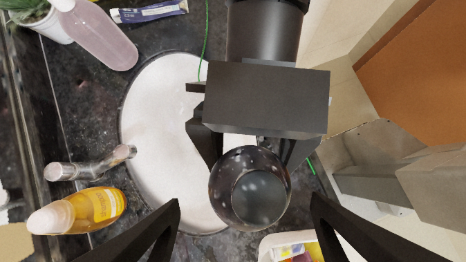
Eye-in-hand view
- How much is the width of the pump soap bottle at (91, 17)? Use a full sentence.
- To grasp the pump soap bottle at (91, 17), the gripper must open about 7.2cm.
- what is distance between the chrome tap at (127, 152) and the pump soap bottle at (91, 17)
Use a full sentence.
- Between the chrome tap at (127, 152) and the pump soap bottle at (91, 17), the distance is 22.8cm.
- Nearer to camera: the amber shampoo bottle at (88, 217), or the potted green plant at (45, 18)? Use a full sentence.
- Between the amber shampoo bottle at (88, 217) and the potted green plant at (45, 18), the lens is nearest to the amber shampoo bottle.
